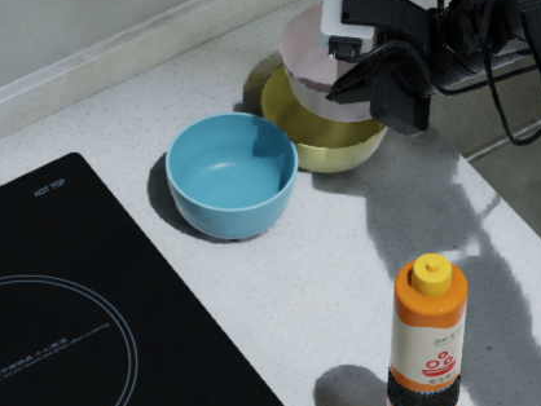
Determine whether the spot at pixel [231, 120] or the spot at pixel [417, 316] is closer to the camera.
The spot at pixel [417, 316].
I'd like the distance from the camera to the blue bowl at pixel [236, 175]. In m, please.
2.04 metres.
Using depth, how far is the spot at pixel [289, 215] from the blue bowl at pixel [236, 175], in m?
0.06 metres.
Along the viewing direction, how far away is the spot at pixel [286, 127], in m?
2.08 metres.
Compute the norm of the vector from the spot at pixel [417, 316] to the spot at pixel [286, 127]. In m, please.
0.43 metres.
